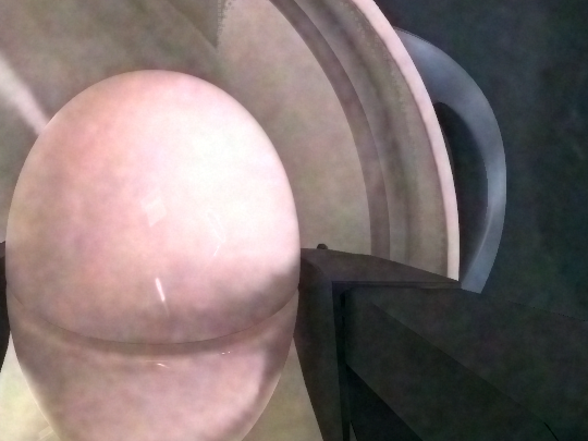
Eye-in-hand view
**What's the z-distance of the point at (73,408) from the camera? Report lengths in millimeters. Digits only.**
114

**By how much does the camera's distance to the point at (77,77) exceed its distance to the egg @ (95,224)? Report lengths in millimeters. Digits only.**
48

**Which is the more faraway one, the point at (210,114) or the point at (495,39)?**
point at (495,39)

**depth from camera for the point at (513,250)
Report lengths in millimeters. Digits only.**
223

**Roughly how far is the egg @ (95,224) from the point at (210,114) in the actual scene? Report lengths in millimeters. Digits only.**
18

